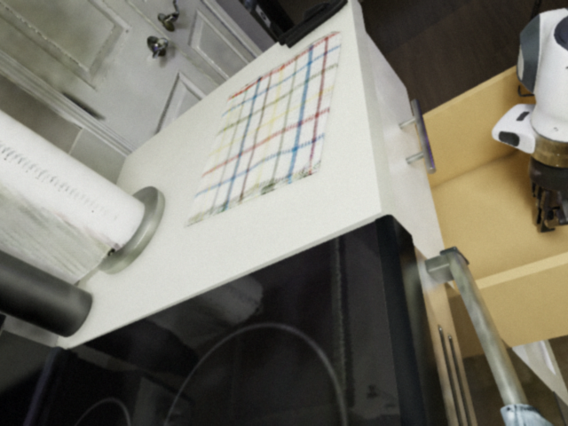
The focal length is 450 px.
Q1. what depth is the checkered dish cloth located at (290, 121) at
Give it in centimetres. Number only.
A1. 63

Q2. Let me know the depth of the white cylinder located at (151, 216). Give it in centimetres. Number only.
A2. 73

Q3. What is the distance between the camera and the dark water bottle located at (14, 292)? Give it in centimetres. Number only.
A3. 65

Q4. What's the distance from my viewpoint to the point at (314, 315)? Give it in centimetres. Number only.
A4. 42

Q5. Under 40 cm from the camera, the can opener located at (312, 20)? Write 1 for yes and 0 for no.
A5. 0

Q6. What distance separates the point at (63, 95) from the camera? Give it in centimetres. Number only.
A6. 102

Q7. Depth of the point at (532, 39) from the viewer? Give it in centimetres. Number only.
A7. 59

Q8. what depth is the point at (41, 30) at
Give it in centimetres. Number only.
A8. 104

